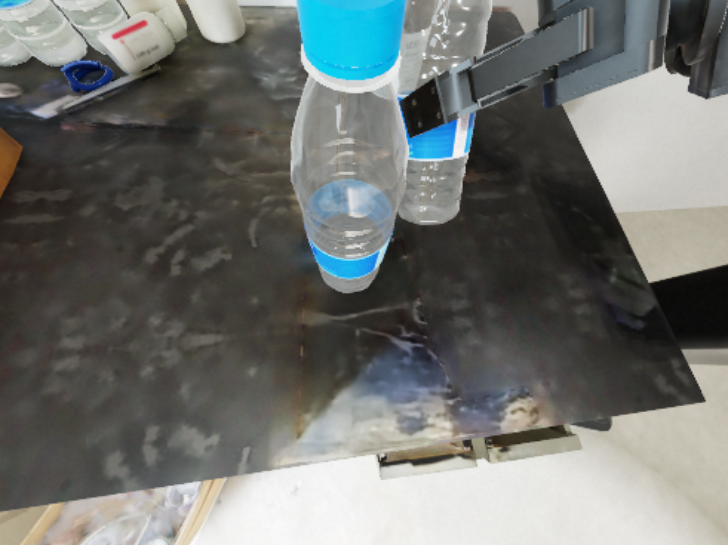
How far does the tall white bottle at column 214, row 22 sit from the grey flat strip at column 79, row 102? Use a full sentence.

The distance from the grey flat strip at column 79, row 102 to the tall white bottle at column 214, row 22 is 21 cm.

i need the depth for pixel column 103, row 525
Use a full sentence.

In this image, the depth of pixel column 103, row 525 is roughly 65 cm.

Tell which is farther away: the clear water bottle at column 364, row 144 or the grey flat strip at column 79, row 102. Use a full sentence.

Of the clear water bottle at column 364, row 144 and the grey flat strip at column 79, row 102, the more distant from the viewpoint is the grey flat strip.

